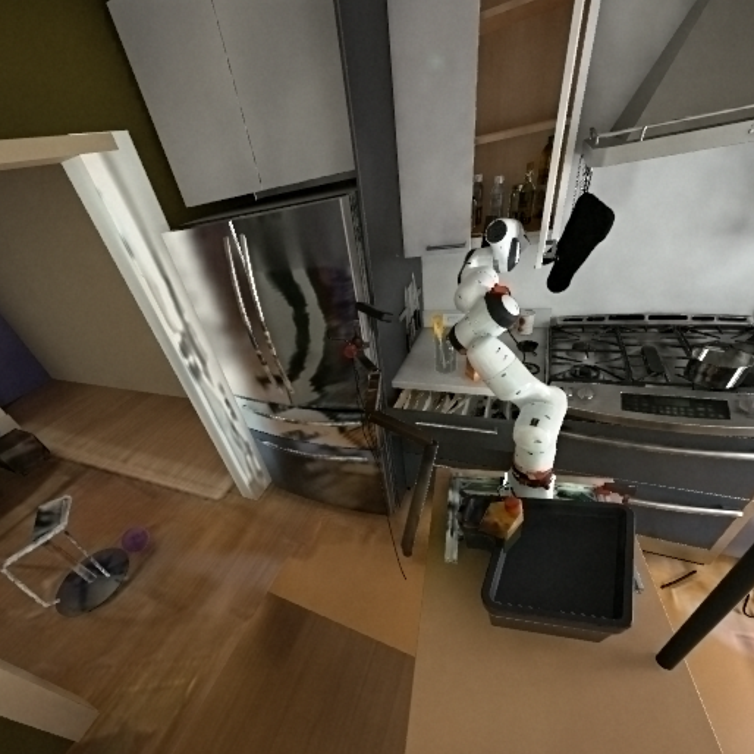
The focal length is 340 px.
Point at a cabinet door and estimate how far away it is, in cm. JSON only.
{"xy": [432, 135], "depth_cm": 134.2}
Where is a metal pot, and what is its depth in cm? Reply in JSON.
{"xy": [725, 368], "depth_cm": 115.6}
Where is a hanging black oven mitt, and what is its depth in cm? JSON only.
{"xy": [591, 228], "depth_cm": 126.4}
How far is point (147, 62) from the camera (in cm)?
134.3
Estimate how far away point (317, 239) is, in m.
1.23
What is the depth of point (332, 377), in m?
1.60
